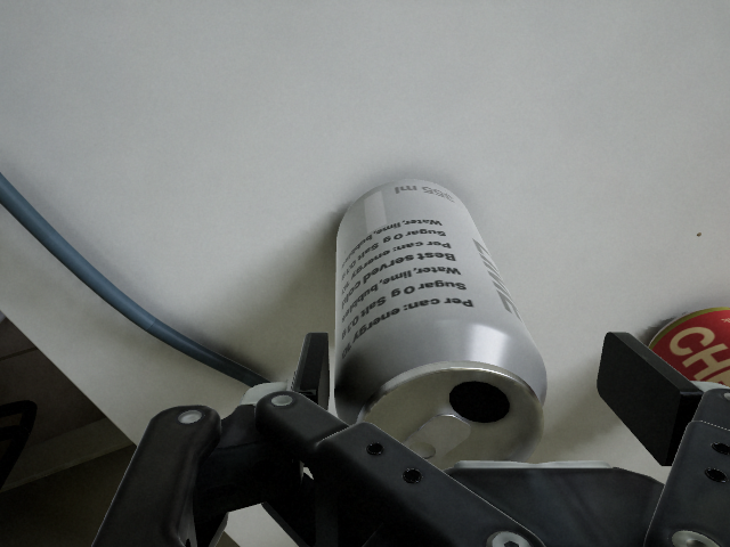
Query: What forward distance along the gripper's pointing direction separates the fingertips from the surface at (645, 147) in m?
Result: 0.077 meters.
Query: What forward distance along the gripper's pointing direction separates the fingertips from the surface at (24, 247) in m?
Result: 0.081 meters.
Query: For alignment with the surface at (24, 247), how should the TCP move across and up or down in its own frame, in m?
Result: Left 0.193 meters and up 0.013 meters.
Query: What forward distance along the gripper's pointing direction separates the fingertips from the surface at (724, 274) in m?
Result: 0.096 meters.
